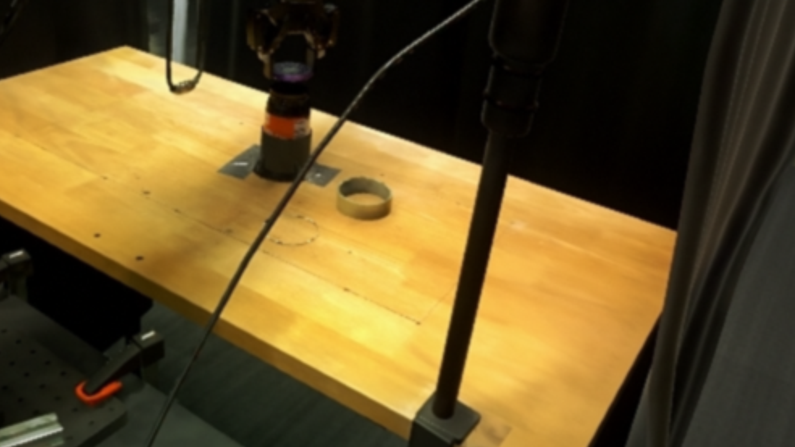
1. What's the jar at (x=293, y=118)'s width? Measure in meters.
0.07
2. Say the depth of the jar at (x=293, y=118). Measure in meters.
1.22
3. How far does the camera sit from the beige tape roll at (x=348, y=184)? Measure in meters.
1.21
